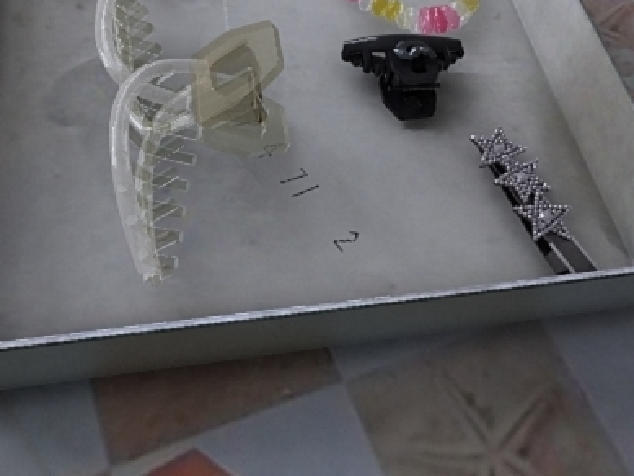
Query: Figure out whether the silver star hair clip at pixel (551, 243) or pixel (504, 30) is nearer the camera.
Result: the silver star hair clip at pixel (551, 243)
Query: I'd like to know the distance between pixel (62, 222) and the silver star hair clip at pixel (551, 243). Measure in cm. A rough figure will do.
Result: 15 centimetres
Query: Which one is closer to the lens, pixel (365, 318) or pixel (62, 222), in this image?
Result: pixel (365, 318)
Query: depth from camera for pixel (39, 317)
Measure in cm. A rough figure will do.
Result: 16 centimetres
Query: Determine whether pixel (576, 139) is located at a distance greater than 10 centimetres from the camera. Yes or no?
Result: yes
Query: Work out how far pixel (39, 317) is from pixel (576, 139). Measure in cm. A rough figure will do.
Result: 19 centimetres
